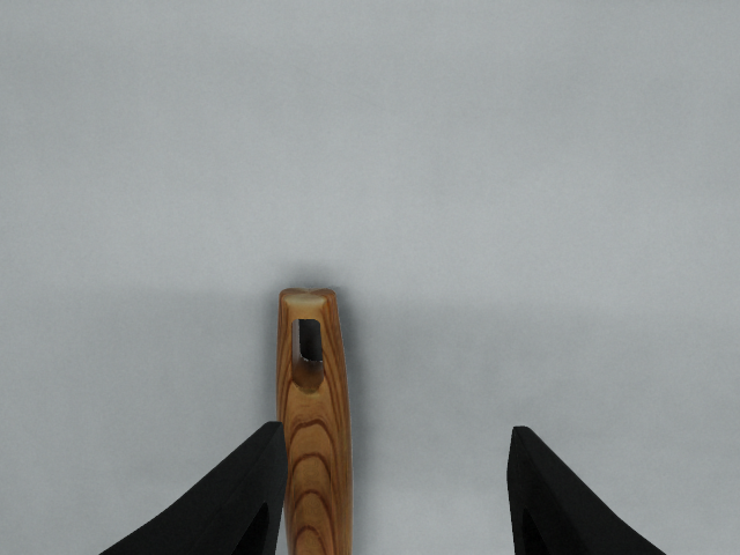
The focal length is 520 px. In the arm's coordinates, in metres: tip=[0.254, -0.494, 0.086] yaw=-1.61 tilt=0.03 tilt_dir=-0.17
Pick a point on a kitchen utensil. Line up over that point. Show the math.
Kitchen utensil: at (312, 511)
Going straight down, the gripper lands at: (401, 308)
Offset right in the image: about -0.028 m
Offset up in the image: about -0.063 m
Image right, in the arm's axes = (cos(yaw), sin(yaw)) = (cos(-1.61), sin(-1.61)) = (-0.039, -0.999)
Image up, in the arm's axes = (-sin(yaw), cos(yaw)) = (0.999, -0.039)
Move = offset right * image right + offset up * image up = -0.028 * (-0.039, -0.999) + (-0.063) * (0.999, -0.039) = (-0.062, 0.030) m
New position = tip + move = (0.254, -0.494) + (-0.062, 0.030) = (0.192, -0.464) m
Length of the move = sqrt((-0.062)^2 + 0.030^2) = 0.069 m
Lined up already (within 0.02 m)? 0.069 >= 0.02, so no
